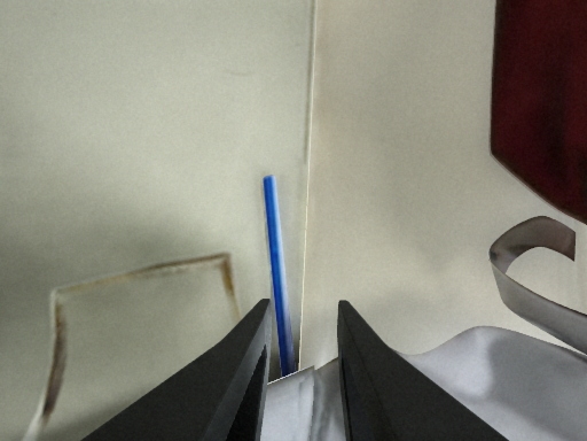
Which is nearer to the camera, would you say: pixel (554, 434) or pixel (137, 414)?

pixel (137, 414)

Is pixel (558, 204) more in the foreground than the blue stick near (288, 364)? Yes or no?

no

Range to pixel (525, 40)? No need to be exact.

approx. 18cm

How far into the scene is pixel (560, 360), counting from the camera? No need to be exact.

approx. 12cm

